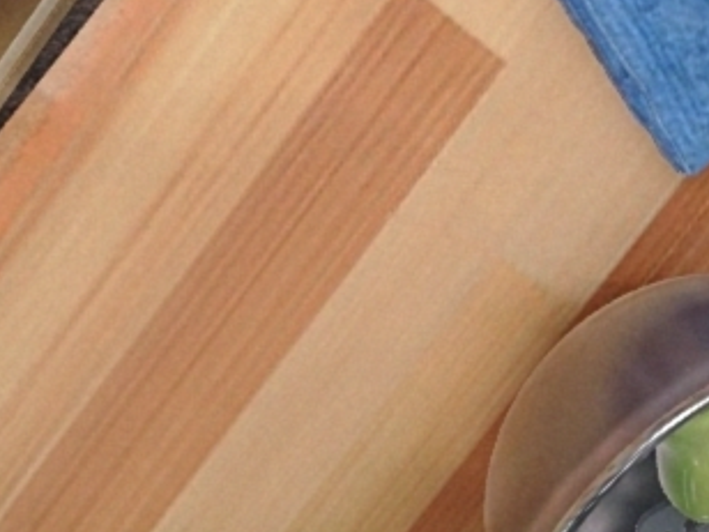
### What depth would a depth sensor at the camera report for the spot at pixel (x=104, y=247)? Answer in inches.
Somewhere near 5.4 inches.

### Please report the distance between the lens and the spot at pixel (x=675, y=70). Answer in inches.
4.1 inches, roughly.

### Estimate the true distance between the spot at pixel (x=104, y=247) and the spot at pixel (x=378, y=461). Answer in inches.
Just about 3.4 inches.

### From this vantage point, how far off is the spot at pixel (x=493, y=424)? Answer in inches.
About 6.2 inches from the camera.

